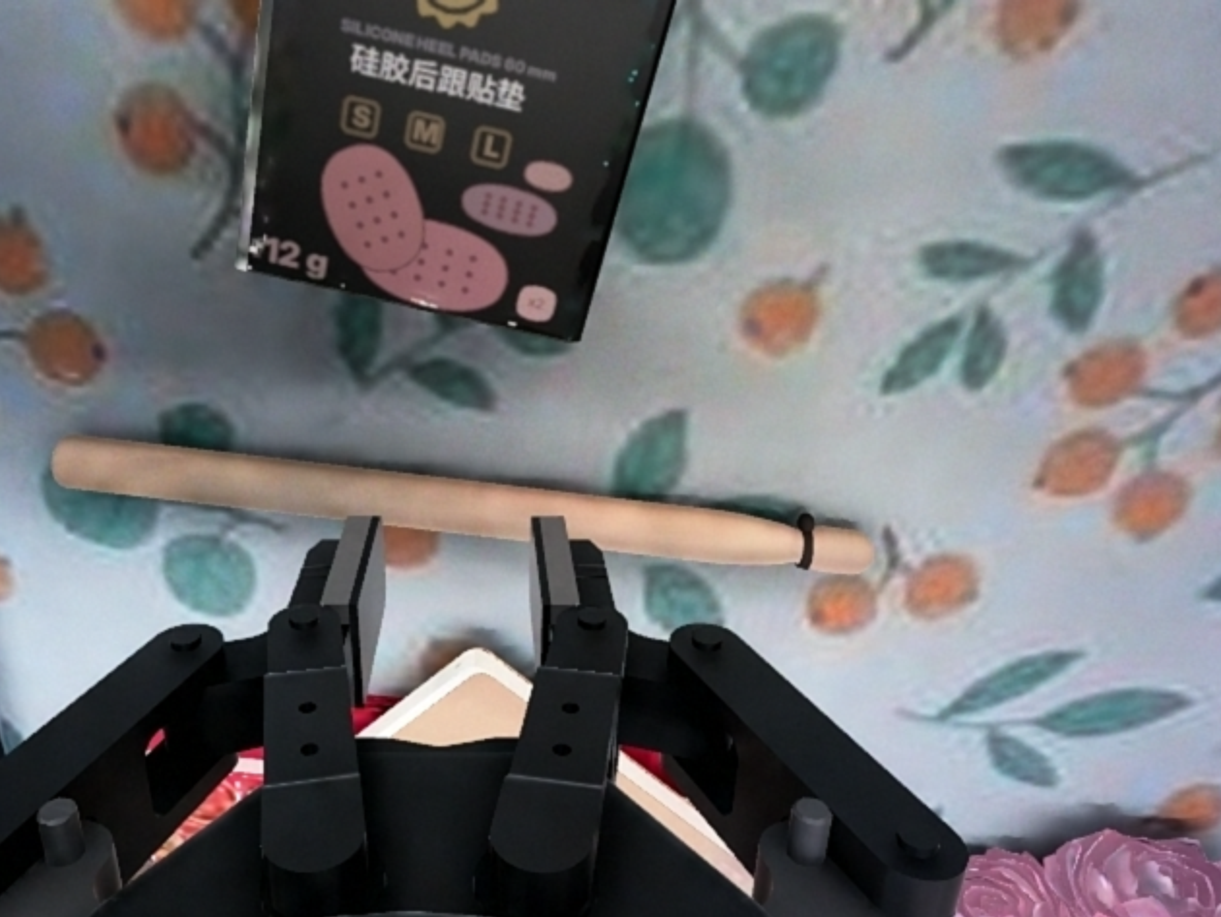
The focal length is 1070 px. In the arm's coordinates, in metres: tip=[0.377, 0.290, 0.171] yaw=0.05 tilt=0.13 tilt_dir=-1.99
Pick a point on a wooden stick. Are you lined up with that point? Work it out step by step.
Wooden stick: at (415, 512)
Going straight down, the gripper lands at: (484, 376)
Gap right in the image ~ -0.019 m
Gap up in the image ~ -0.035 m
Image right, in the arm's axes = (cos(yaw), sin(yaw)) = (cos(0.05), sin(0.05)) = (0.999, 0.050)
Image up, in the arm's axes = (-sin(yaw), cos(yaw)) = (-0.050, 0.999)
Move = gap right * image right + gap up * image up = -0.019 * (0.999, 0.050) + (-0.035) * (-0.050, 0.999) = (-0.017, -0.036) m
Target = tip + move = (0.377, 0.290) + (-0.017, -0.036) = (0.360, 0.254) m
Length of the move = sqrt((-0.017)**2 + (-0.036)**2) = 0.040 m
Lined up (within 0.02 m)? 0.040 >= 0.02, so no
